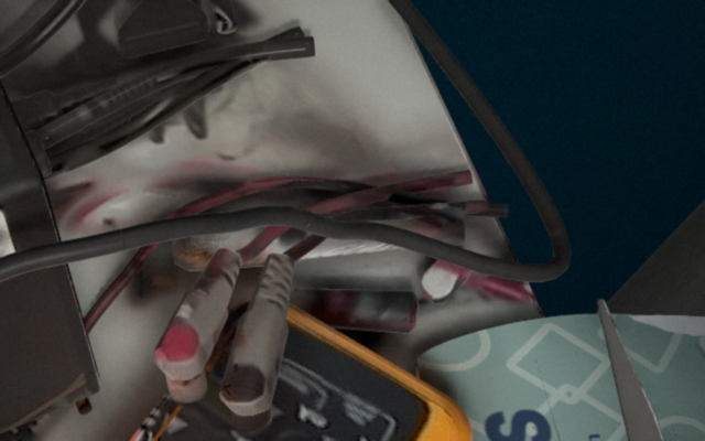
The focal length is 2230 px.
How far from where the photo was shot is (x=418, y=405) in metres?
0.584

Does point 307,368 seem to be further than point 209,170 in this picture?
No

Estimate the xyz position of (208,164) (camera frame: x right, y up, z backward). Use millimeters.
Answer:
(-42, 16, -654)

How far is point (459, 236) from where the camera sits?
63.2 centimetres

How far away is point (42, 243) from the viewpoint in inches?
20.73

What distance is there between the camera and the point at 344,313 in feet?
2.037

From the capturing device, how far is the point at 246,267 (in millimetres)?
635

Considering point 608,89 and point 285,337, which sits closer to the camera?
point 285,337

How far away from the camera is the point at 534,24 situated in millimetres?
1564

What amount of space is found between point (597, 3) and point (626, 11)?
0.068 feet

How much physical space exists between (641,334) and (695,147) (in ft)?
2.989

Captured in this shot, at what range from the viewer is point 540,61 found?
1551 millimetres

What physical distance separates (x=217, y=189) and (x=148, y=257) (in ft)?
0.107

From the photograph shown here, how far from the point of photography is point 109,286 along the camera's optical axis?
63.1 cm

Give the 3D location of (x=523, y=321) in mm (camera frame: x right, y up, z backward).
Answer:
(47, -28, -616)

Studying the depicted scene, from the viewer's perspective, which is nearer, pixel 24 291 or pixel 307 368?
pixel 24 291

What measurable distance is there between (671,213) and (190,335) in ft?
3.170
